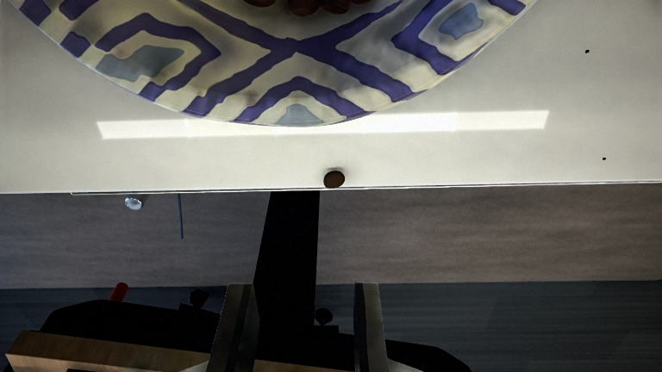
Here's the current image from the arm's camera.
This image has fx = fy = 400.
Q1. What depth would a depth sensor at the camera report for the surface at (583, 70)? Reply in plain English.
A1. I'd say 14.4 cm.

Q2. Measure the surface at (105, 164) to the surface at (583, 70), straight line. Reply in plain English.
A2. My estimate is 19.3 cm.

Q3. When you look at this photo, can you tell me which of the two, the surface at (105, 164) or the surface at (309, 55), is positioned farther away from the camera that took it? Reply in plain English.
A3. The surface at (105, 164) is further away.

